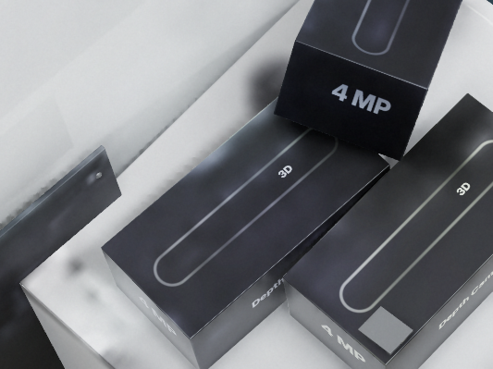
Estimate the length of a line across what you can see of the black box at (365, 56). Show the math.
True size ~ 10.1 cm
Endpoints: (298, 31), (431, 81)
Apparent size = sqrt((431 - 298)**2 + (81 - 31)**2) = 142 px
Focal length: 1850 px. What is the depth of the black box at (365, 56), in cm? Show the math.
Depth = focal length * true size / apparent size = 1850 * 10.1 / 142 = 131.6 cm
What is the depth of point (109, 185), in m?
1.433
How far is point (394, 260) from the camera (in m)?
1.327
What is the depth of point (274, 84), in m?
1.486
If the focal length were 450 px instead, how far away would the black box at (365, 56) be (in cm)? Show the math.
Depth = focal length * true size / apparent size = 450 * 10.1 / 142 = 32.0 cm
